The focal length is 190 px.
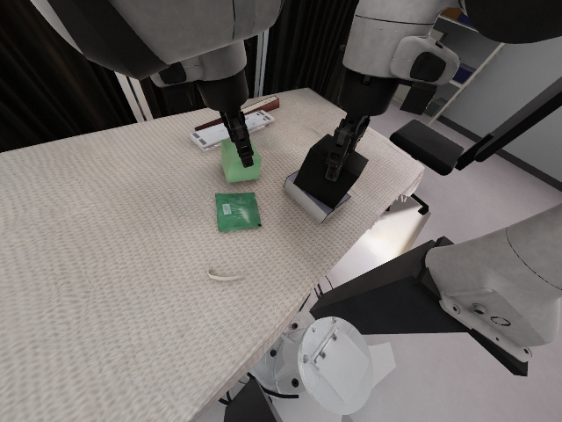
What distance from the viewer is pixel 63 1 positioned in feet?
0.32

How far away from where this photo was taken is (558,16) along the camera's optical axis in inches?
4.32

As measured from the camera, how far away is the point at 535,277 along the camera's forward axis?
0.27 m

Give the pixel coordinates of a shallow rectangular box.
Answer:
(321,210)

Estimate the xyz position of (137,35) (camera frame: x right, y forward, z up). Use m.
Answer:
(-0.092, 0.119, 0.113)

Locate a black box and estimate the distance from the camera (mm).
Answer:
(327,194), 383 mm

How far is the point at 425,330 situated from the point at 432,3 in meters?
0.59

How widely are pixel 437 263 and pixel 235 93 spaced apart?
499 mm

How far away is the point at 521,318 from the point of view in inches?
11.93

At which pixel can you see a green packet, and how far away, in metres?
[241, 205], 0.402 metres

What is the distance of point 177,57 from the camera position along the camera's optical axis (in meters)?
0.15

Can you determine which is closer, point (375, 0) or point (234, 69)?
point (375, 0)

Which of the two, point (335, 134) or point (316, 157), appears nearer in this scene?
point (335, 134)

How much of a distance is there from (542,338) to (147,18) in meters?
0.63

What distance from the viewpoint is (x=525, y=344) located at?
1.065ft

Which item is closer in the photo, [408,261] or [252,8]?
[252,8]

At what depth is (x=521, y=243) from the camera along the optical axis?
0.28 metres

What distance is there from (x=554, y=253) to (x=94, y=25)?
519 mm

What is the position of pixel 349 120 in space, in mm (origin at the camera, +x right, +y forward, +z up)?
(102, 274, 133)

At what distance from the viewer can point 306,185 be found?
39.9 centimetres
